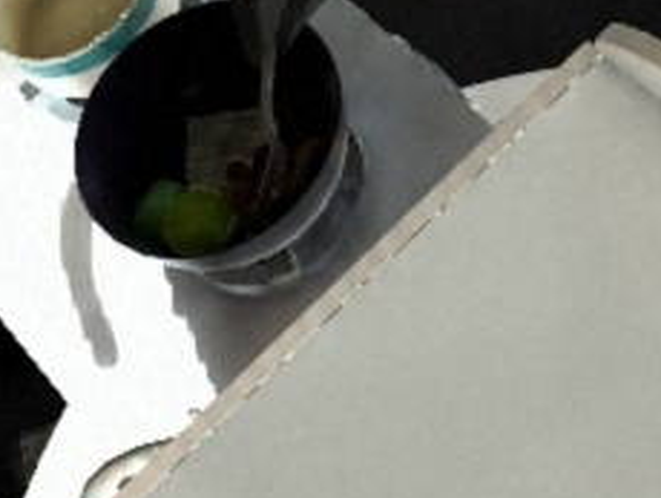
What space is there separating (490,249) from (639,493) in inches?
4.21

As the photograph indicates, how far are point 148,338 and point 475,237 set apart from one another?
51.6 cm

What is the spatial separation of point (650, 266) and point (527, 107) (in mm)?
81

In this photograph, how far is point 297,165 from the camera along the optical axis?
1115 mm

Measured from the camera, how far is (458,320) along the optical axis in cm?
68.8

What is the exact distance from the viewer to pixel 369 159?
3.874ft

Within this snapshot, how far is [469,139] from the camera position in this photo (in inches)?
45.73

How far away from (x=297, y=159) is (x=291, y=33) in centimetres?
8.8

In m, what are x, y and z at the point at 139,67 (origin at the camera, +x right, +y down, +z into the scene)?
(-0.117, -0.111, 1.178)

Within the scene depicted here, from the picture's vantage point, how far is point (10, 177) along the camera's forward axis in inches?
50.20

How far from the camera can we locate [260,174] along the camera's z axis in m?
1.123

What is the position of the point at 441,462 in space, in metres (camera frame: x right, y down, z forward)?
(0.038, 0.073, 0.668)

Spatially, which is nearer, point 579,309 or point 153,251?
point 579,309

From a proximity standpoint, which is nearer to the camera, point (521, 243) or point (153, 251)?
point (521, 243)

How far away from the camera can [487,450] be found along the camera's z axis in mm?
664

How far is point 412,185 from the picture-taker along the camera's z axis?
3.814ft
